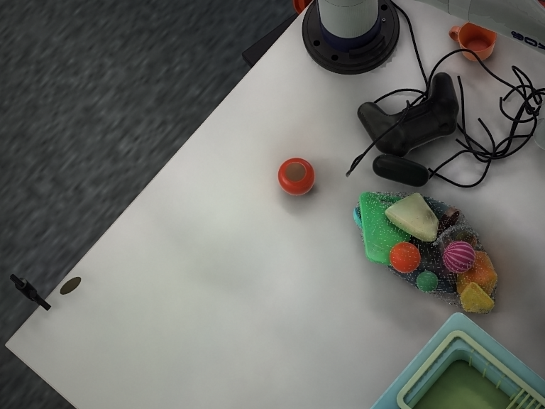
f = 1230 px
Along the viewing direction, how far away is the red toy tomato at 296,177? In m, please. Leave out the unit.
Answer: 1.87
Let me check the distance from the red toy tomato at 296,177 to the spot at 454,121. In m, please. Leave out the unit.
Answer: 0.26
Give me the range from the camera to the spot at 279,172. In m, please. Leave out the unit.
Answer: 1.88
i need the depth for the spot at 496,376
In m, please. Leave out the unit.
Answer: 1.69
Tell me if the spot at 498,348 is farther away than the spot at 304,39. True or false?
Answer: False
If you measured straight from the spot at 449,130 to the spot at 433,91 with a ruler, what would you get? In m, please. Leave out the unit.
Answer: 0.07
